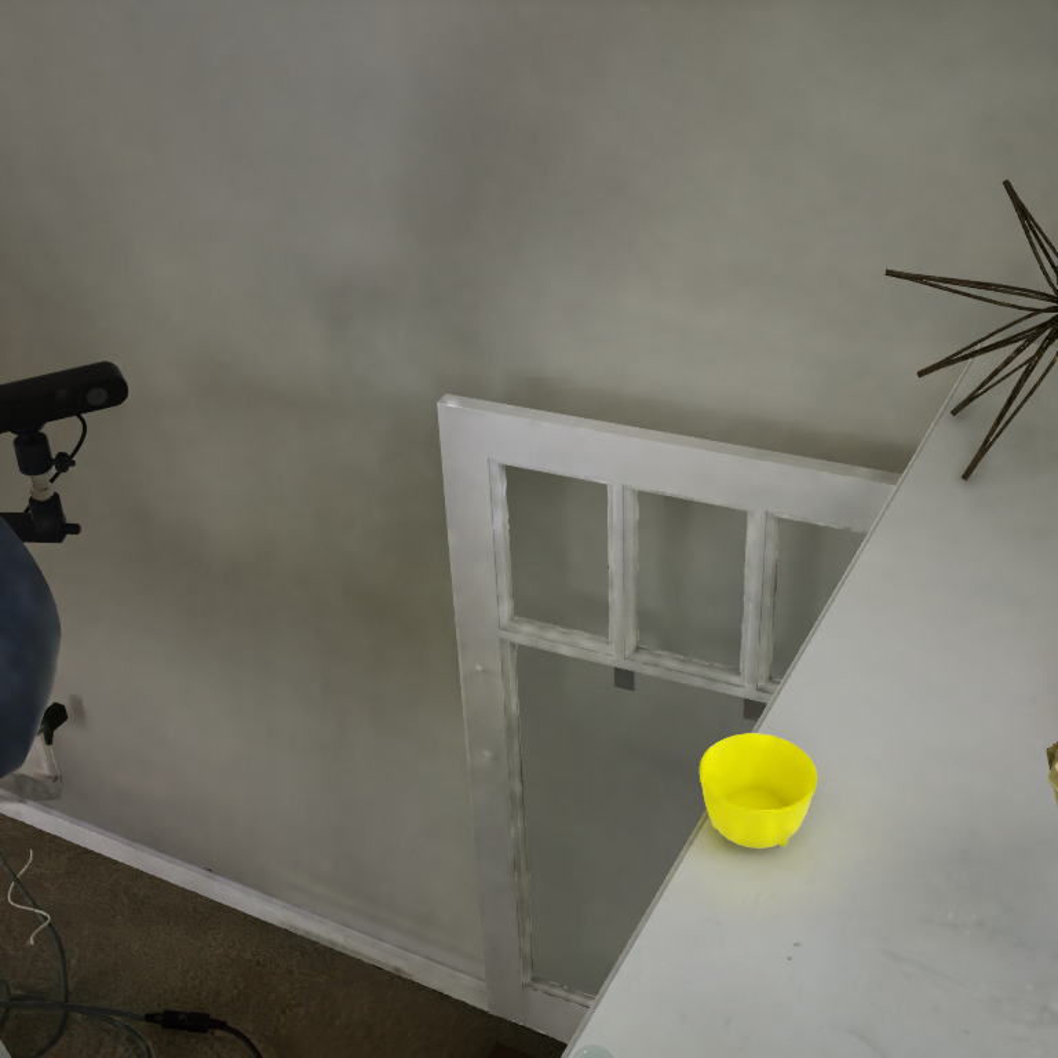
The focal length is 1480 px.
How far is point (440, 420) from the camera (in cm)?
140.3
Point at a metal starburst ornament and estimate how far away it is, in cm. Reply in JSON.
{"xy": [938, 365], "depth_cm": 99.8}
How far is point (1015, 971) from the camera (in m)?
0.673
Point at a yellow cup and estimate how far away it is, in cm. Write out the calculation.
Pixel: (756, 788)
Edges: (758, 734), (758, 848)
Apparent span = 848 - 734 = 114 px
True span ~ 6.0 cm
Distance from the camera = focal length * true span / apparent span = 1480 * 6.0 / 114 = 77.9 cm
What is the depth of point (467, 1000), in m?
1.997
